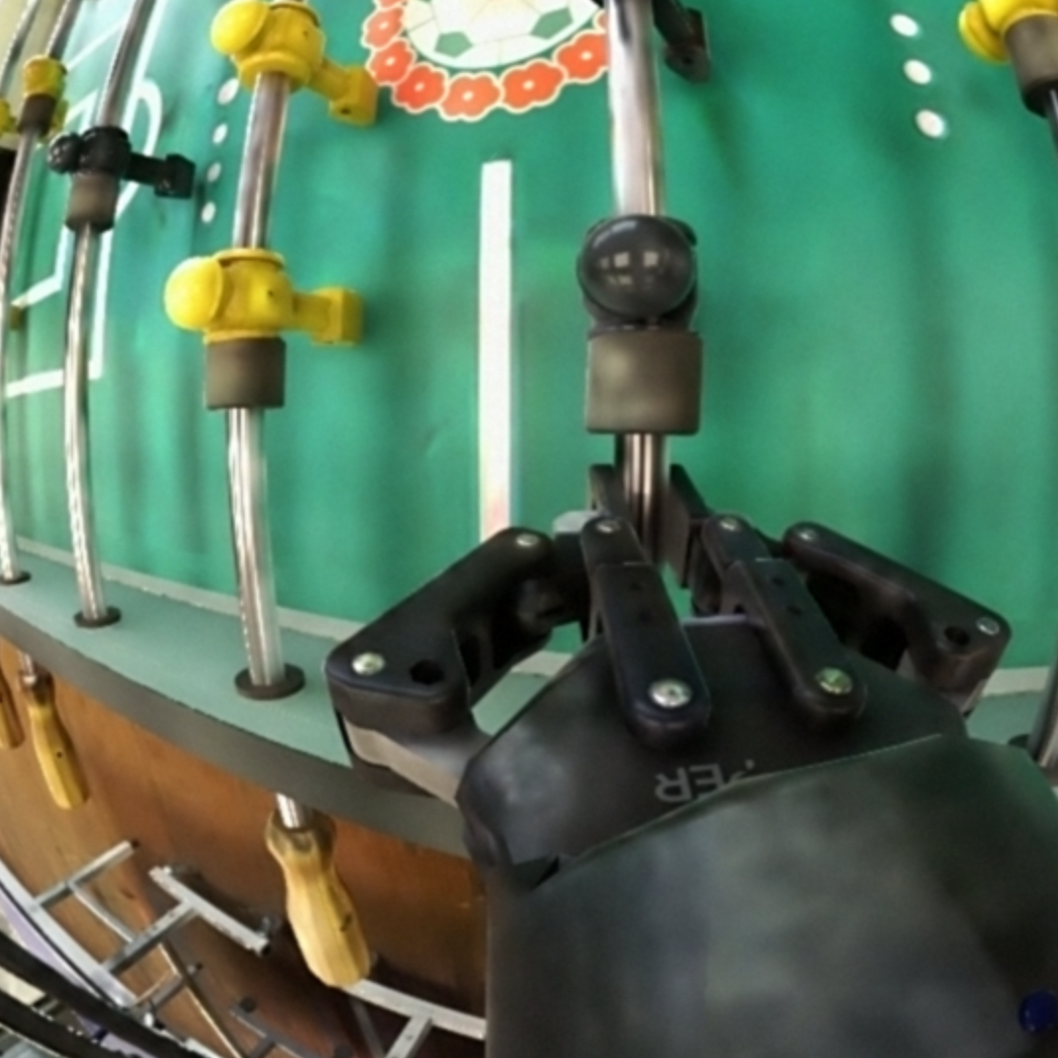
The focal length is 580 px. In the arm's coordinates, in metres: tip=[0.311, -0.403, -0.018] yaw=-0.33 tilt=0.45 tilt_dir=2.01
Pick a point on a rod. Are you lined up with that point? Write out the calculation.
Rod: pixel (997, 38)
Spot straight below the gripper: (654, 473)
Error right in the image: about 0.141 m
Error up in the image: about 0.169 m
Image right, in the arm's axes = (cos(yaw), sin(yaw)) = (cos(-0.33), sin(-0.33)) = (0.946, -0.324)
Image up, in the arm's axes = (-sin(yaw), cos(yaw)) = (0.324, 0.946)
Move = error right * image right + error up * image up = 0.141 * (0.946, -0.324) + 0.169 * (0.324, 0.946) = (0.188, 0.114) m
Goal = tip + move = (0.311, -0.403) + (0.188, 0.114) = (0.499, -0.289) m
Distance to move = sqrt(0.188^2 + 0.114^2) = 0.220 m
Lined up (within 0.02 m)? 0.220 >= 0.02, so no
